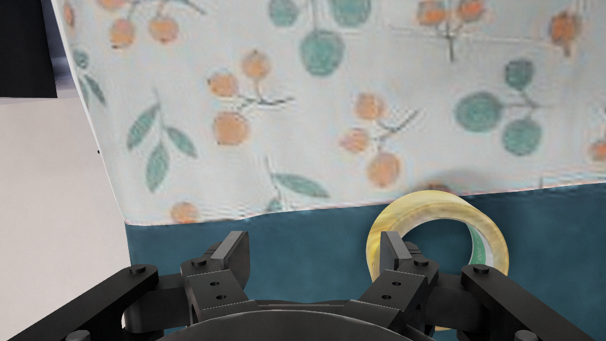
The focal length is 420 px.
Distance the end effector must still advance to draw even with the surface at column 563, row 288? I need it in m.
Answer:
0.157 meters
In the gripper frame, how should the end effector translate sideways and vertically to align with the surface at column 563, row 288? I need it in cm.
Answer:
20.7 centimeters to the right / 8.9 centimeters down
